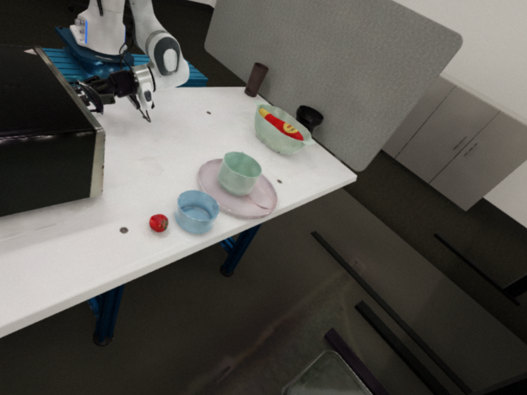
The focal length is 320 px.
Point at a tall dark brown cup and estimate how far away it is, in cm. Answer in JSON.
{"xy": [254, 81], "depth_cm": 157.4}
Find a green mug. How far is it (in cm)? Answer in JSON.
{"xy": [227, 170], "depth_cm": 94.4}
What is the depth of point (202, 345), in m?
1.226
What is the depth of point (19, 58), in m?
0.741
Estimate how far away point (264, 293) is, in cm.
150.8
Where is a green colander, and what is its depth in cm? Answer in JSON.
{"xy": [275, 142], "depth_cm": 125.3}
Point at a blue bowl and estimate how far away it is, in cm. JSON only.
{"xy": [201, 206], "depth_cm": 89.5}
